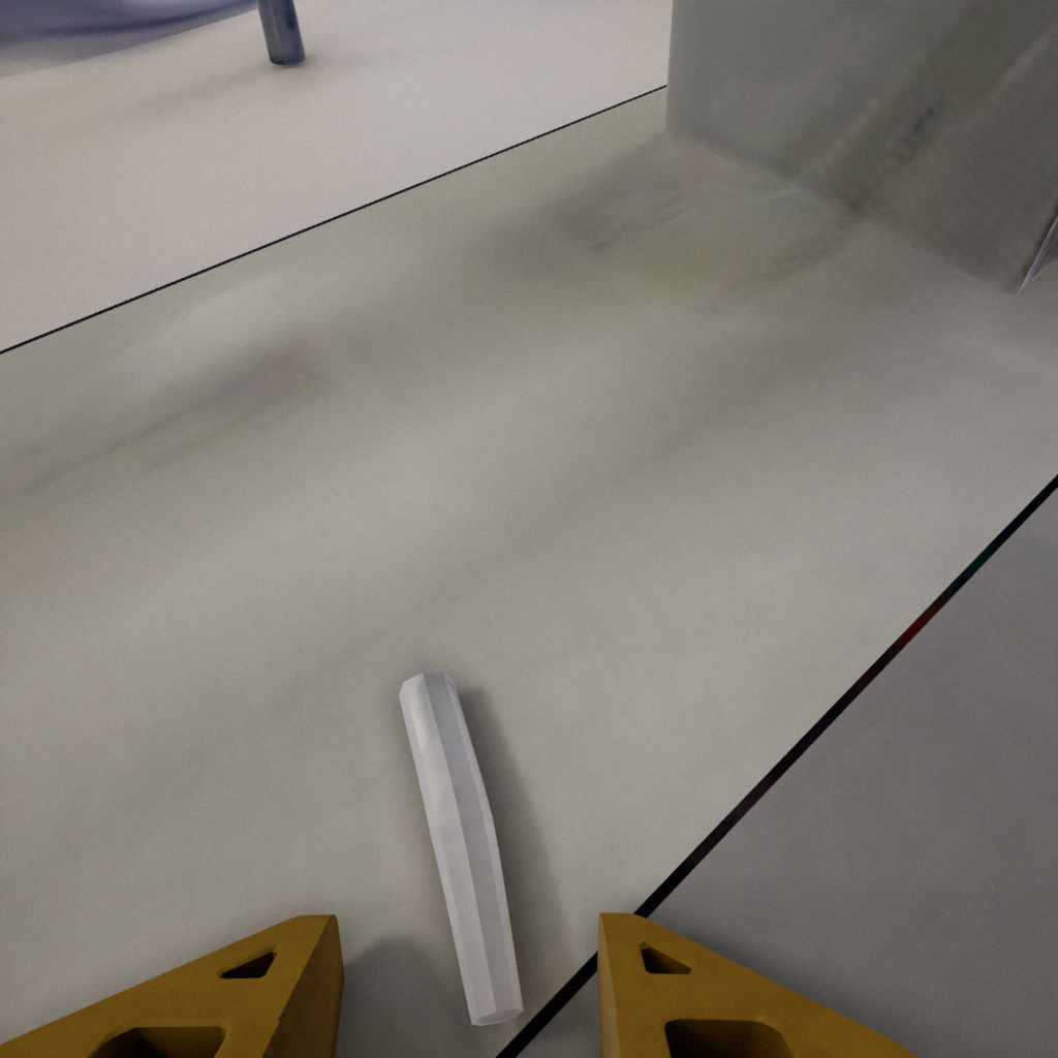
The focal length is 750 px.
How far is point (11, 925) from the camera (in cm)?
9.8
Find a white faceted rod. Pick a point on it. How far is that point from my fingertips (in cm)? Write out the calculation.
Where the fingertips would meet: at (469, 936), depth ≈ 9.2 cm
White faceted rod: at (464, 869), depth ≈ 9.3 cm
Forward = object depth − fingertip depth = 9.3 − 9.2 = 0.1 cm
Right of the fingertips ≈ -0.1 cm
Down from the fingertips ≈ -0.8 cm
Straight-line distance = √(forward² + right² + down²) = √(0.1² + (-0.1)² + (-0.8)²) = 0.8 cm
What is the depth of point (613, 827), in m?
0.11
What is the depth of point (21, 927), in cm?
9.8
